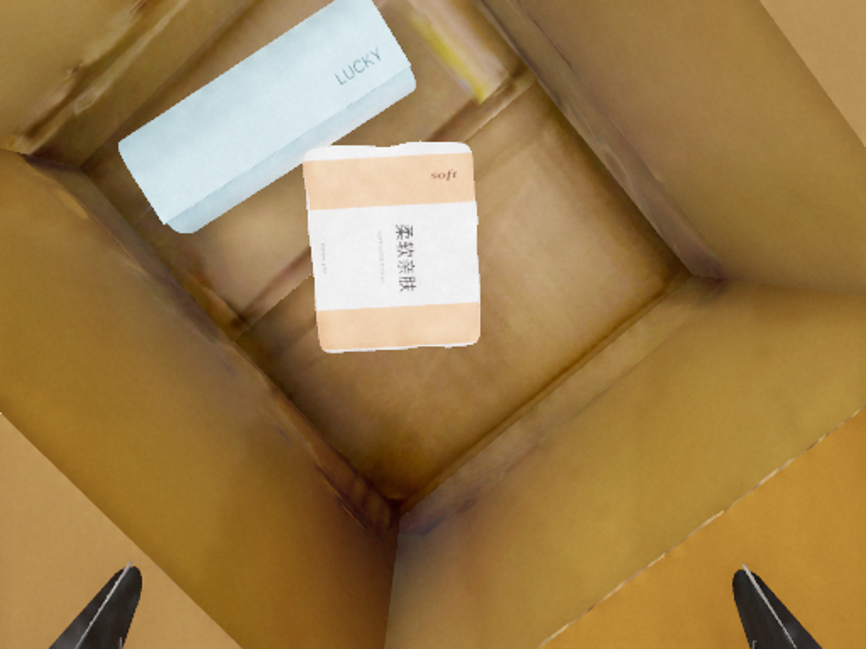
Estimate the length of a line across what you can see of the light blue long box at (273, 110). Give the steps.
Physical size: about 15.4 cm
Opposite edges: (144, 194), (392, 34)
Size in pixels = sqrt((392 - 144)^2 + (194 - 34)^2) = 295 px
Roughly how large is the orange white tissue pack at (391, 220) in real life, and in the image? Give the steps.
Physical size: about 10.5 cm
Opposite edges: (387, 147), (398, 349)
Size in pixels = sqrt((398 - 387)^2 + (349 - 147)^2) = 202 px
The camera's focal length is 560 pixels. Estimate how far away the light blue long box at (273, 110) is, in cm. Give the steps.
Depth = focal length * physical size / size in pixels = 560 * 15.4 / 295 = 29.2 cm
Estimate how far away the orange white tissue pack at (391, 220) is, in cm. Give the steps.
Depth = focal length * physical size / size in pixels = 560 * 10.5 / 202 = 29.1 cm
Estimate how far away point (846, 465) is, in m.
0.155
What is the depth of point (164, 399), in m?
0.234
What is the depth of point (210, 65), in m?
0.318
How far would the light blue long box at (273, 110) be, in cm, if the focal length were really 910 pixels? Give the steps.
Depth = focal length * physical size / size in pixels = 910 * 15.4 / 295 = 47.5 cm
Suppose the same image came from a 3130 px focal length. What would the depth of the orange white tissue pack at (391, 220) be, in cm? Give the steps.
Depth = focal length * physical size / size in pixels = 3130 * 10.5 / 202 = 162.7 cm
